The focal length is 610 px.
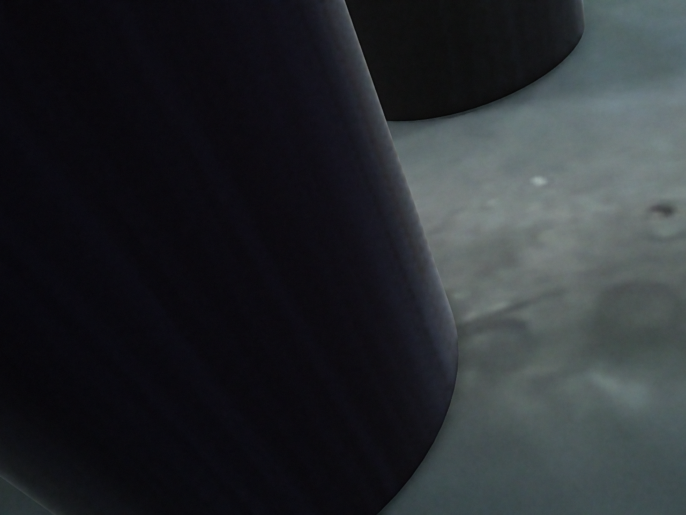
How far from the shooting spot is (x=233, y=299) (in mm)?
81

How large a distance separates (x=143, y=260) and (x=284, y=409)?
1.39 inches

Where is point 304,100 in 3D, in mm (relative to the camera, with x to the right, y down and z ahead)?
(-5, -21, 81)

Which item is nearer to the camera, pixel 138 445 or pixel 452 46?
pixel 138 445

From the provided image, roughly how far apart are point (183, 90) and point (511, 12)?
163 millimetres

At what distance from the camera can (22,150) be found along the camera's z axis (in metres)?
0.061

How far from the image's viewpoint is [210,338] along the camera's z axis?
0.267 ft

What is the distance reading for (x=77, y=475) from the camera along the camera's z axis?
0.092 metres

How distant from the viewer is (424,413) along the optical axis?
12.2 centimetres

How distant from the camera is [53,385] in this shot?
0.078 m

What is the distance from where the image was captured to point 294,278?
8.6 cm

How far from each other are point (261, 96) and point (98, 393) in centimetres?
4.4

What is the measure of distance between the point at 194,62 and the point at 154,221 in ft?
0.061

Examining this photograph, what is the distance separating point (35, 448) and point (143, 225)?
0.136 feet

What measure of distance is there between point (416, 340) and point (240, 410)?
3.9 cm

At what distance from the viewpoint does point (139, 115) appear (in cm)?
6.5

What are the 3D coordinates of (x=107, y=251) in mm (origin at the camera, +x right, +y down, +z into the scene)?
(-27, -1, 69)

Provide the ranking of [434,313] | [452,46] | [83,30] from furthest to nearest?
[452,46]
[434,313]
[83,30]

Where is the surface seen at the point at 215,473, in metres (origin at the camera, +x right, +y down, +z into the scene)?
(-0.020, 0.034, 0.095)

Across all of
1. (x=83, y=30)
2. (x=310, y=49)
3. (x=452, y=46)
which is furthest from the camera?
(x=452, y=46)

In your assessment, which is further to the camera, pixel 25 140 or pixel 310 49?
pixel 310 49

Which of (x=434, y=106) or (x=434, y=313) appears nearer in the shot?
(x=434, y=313)

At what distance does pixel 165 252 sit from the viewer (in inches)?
2.86
